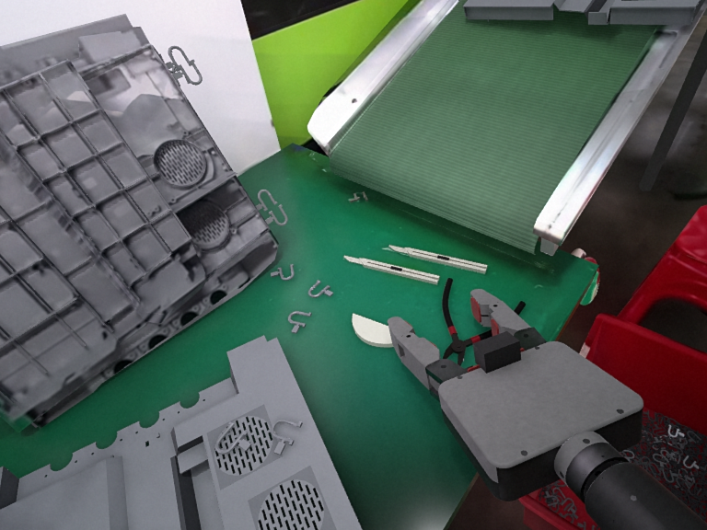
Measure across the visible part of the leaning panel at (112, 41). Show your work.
True size ≈ 8.7 cm
Opposite edges: (79, 52), (142, 32)
Size in pixels = √((142 − 79)² + (52 − 32)²) = 66 px
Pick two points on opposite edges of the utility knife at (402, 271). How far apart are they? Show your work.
True size ≈ 16.6 cm
Opposite edges: (345, 258), (438, 280)
Size in pixels = √((438 − 345)² + (280 − 258)²) = 96 px
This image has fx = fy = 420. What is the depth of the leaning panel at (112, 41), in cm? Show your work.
Distance = focal length × true size / size in pixels = 420 × 8.7 / 66 = 55.4 cm
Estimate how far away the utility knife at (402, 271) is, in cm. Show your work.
Distance = focal length × true size / size in pixels = 420 × 16.6 / 96 = 72.6 cm
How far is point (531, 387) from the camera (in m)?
0.38
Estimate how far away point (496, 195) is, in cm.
65.0
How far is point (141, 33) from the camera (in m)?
0.58
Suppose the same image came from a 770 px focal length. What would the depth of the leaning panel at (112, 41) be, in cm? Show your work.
Distance = focal length × true size / size in pixels = 770 × 8.7 / 66 = 101.5 cm
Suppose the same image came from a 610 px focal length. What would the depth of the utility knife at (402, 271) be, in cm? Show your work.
Distance = focal length × true size / size in pixels = 610 × 16.6 / 96 = 105.5 cm
